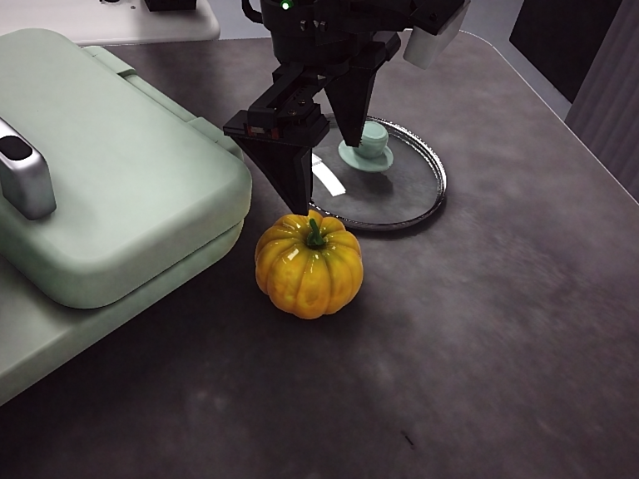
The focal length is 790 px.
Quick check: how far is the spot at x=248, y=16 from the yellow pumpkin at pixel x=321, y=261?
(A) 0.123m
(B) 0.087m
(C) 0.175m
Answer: (C) 0.175m
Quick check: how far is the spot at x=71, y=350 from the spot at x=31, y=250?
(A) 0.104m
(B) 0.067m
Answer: (B) 0.067m
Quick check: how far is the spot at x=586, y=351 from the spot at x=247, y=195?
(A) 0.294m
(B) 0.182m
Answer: (A) 0.294m
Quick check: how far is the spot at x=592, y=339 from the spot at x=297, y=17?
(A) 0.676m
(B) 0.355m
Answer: (B) 0.355m
